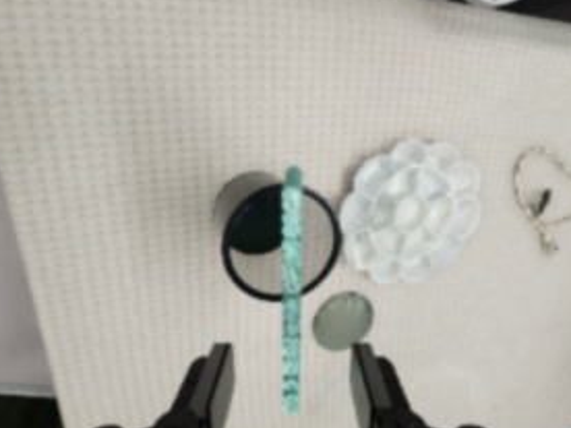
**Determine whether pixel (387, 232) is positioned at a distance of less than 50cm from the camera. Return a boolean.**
True

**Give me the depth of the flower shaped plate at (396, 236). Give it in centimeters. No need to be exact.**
41cm

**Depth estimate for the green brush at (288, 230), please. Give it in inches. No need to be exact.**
7in

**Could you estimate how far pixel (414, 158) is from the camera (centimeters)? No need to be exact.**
39cm

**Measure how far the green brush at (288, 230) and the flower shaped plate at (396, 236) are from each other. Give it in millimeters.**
277mm

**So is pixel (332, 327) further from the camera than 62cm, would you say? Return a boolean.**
False

